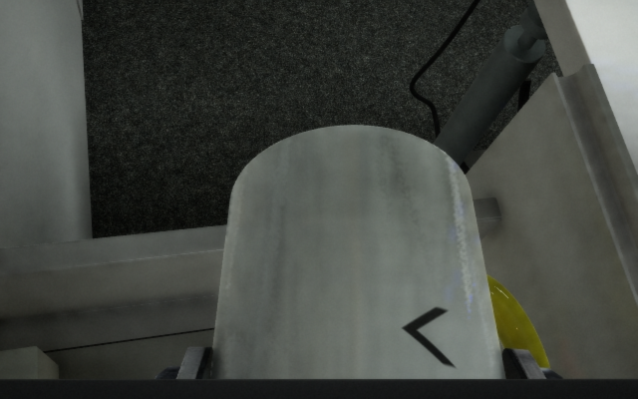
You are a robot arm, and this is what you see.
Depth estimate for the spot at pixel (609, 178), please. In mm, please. 265 mm
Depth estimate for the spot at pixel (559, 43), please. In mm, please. 429 mm
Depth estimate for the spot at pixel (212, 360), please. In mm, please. 176 mm
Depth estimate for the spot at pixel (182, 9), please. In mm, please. 1286 mm
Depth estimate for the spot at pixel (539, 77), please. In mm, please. 1367 mm
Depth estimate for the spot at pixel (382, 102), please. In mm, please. 1276 mm
